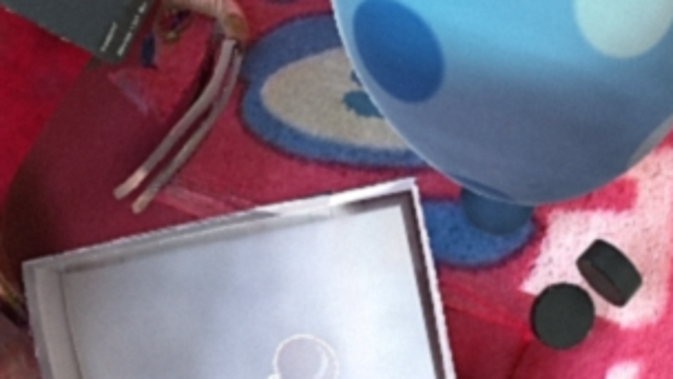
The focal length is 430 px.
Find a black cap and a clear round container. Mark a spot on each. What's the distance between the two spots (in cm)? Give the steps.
Black cap: pixel (605, 260), depth ≈ 16.0 cm
Clear round container: pixel (302, 373), depth ≈ 18.7 cm
Gap in the image plane ≈ 14.1 cm
Depth gap = 18.7 - 16.0 = 2.7 cm
Distance = sqrt(gap in the image plane^2 + depth gap^2) = sqrt(14.1^2 + 2.7^2) = 14.4 cm
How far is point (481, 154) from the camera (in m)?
0.076
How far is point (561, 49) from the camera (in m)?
0.055
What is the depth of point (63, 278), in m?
0.206
